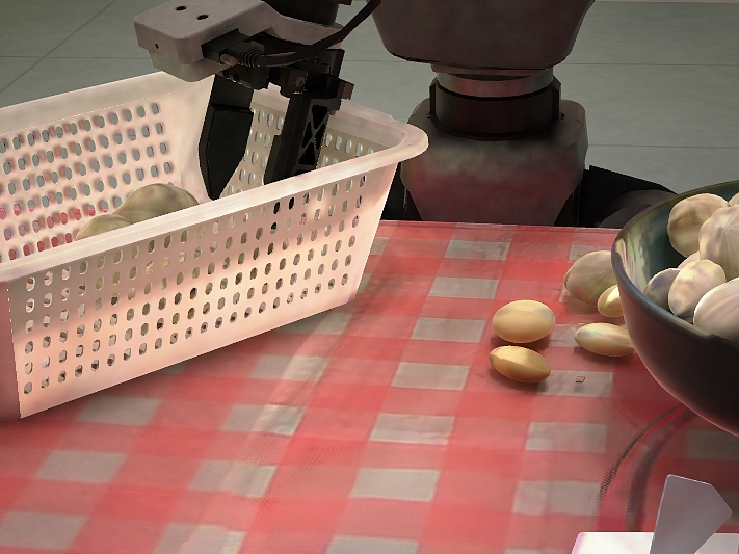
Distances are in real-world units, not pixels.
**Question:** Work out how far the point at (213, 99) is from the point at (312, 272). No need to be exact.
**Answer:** about 0.12 meters

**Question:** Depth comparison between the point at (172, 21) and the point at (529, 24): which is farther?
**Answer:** the point at (529, 24)

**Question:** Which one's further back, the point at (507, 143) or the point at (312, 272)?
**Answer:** the point at (507, 143)

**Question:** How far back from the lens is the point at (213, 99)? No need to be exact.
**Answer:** about 1.01 meters

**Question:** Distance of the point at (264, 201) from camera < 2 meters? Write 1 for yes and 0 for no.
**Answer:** 1

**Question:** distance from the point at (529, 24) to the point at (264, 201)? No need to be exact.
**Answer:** about 0.38 meters

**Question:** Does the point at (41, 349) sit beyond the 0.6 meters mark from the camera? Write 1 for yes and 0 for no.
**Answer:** 1

